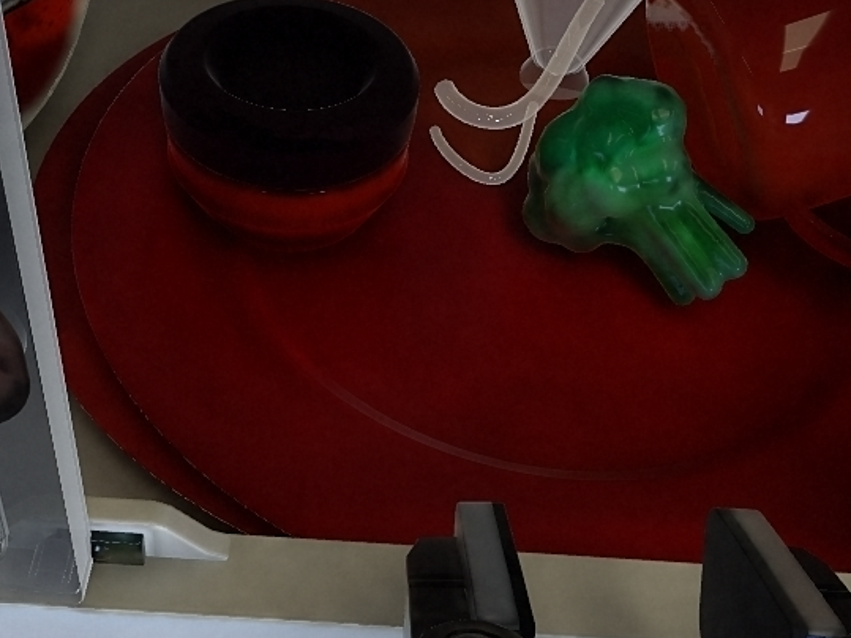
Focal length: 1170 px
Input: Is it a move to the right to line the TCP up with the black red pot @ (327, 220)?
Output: Nope.
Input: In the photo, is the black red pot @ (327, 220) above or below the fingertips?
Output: In the photo, the black red pot @ (327, 220) is above the fingertips.
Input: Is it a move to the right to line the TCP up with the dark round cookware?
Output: Nope.
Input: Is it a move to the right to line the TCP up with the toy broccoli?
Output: Yep.
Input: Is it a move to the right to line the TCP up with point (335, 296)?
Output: Nope.
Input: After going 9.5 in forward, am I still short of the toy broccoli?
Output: Nope.
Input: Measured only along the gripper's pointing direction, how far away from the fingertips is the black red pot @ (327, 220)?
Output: It's 5.6 in.
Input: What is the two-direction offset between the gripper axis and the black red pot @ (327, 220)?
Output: You'd move 1.7 in to the left and 1.1 in up.
